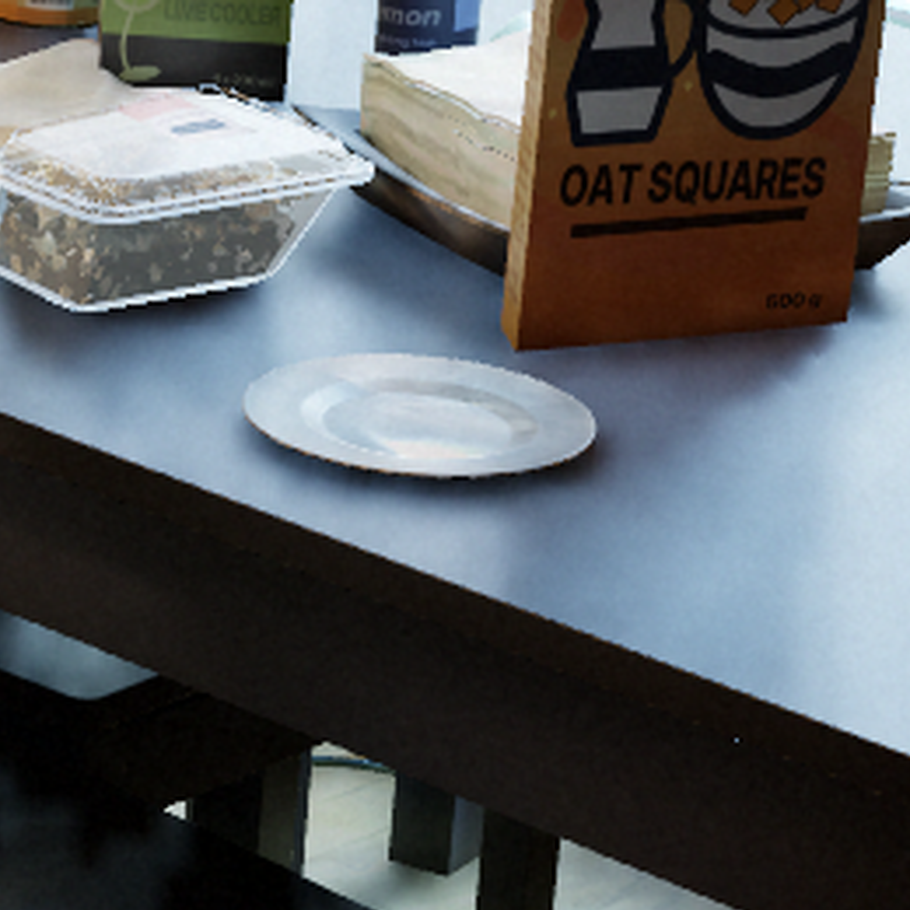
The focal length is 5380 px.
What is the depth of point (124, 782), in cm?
301.2
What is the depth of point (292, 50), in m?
3.151
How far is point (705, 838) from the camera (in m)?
2.329
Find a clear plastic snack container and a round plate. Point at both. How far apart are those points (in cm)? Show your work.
Clear plastic snack container: at (190, 215), depth ≈ 267.3 cm
Round plate: at (449, 400), depth ≈ 259.1 cm
Offset across the image ≈ 15.9 cm
Depth offset = 267.3 - 259.1 = 8.2 cm
Straight-line distance = sqrt(offset across the image^2 + depth offset^2) = sqrt(15.9^2 + 8.2^2) = 17.9 cm
